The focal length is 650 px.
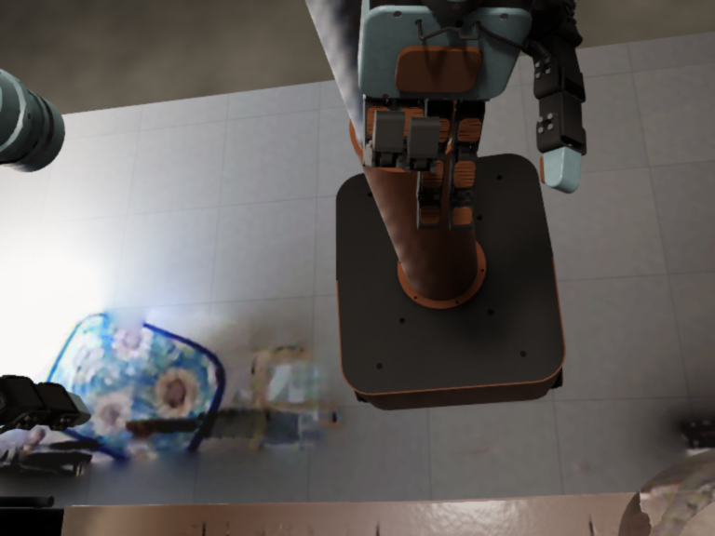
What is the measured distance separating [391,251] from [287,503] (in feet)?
2.847

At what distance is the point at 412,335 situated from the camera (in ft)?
4.519

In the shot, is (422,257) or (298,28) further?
(298,28)

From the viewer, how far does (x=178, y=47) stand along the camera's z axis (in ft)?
7.168

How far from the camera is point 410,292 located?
1.399 m

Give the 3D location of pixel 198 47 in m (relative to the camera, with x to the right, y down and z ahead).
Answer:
(-0.529, -0.734, 2.166)

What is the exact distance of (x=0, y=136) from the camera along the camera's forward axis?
45.4 cm

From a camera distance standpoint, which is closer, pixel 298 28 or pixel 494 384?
pixel 494 384

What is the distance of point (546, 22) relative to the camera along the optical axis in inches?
16.97

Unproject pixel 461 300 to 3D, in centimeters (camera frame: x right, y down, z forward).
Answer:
(21.9, 6.8, 137.0)

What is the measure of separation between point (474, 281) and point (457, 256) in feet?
0.711

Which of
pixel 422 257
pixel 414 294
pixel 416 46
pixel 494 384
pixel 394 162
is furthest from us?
pixel 414 294

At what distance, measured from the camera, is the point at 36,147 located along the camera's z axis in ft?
1.615

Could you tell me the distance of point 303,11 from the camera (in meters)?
2.127

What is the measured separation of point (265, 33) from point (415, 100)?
5.862ft

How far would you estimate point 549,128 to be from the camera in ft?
1.331

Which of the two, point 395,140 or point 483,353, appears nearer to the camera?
point 395,140

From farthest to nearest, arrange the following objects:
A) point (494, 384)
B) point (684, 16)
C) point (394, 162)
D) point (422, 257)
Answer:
point (684, 16)
point (494, 384)
point (422, 257)
point (394, 162)

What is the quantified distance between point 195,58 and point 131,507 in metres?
1.782

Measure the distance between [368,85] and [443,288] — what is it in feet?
2.843

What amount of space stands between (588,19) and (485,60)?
5.479ft

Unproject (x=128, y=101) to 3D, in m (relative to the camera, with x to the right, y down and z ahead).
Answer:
(-0.759, -0.549, 2.147)

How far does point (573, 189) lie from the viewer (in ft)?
1.359
